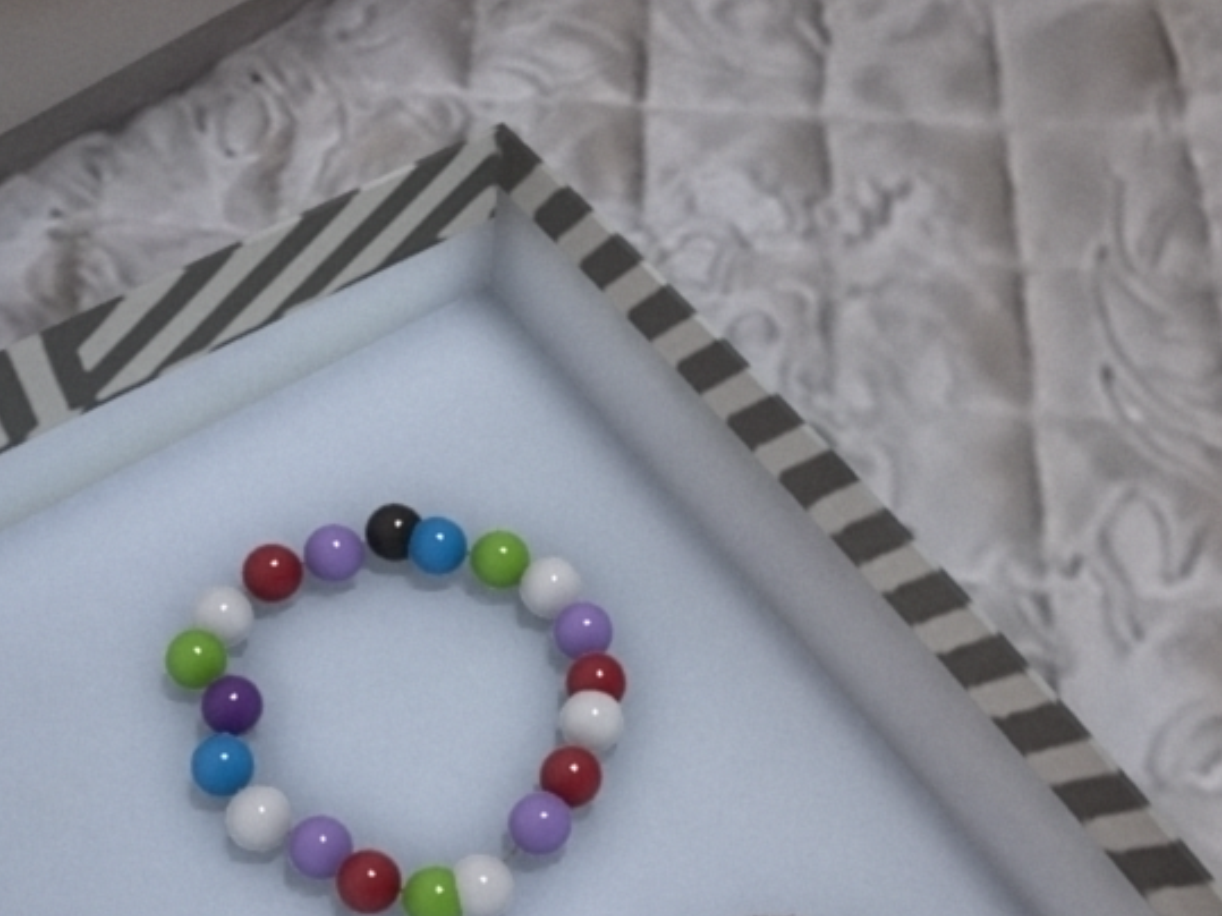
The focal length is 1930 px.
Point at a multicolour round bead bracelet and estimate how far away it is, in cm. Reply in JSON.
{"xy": [434, 543], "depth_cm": 30.6}
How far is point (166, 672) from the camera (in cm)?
30.4
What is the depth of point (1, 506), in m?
0.313
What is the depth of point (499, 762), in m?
0.297
